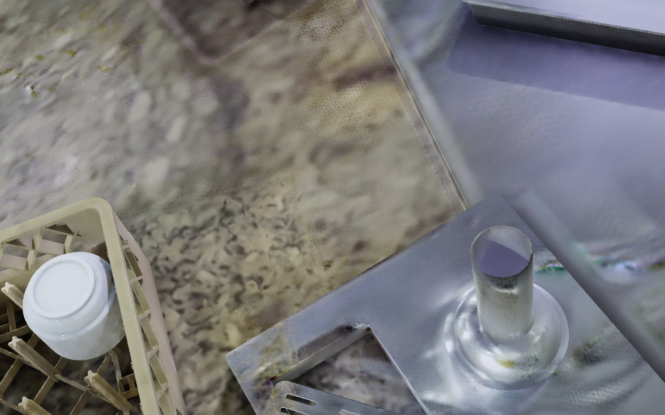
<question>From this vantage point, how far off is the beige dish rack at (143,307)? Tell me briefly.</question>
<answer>Its depth is about 82.4 cm.</answer>
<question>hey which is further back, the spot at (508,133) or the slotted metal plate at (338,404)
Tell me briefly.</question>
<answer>The spot at (508,133) is more distant.</answer>
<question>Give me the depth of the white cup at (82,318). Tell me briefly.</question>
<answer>It's about 77.6 cm away.</answer>
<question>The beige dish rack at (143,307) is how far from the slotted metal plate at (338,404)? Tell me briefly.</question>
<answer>Approximately 19.5 cm.</answer>
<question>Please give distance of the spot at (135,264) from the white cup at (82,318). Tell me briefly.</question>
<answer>About 8.2 cm apart.</answer>
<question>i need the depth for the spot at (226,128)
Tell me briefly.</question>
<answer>About 99.0 cm.</answer>
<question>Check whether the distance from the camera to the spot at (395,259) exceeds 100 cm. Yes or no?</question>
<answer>no</answer>
